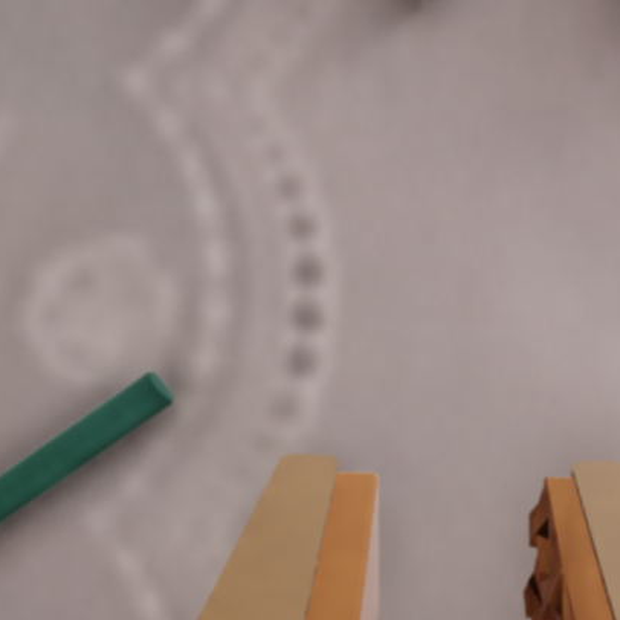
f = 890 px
- From the fingertips, how far forward (along the gripper axis) is point (63, 440)? Reply in plain English.
- Close to 3.9cm.
- Sighting down the gripper, is point (63, 440) within 3.4cm of that line?
- No.
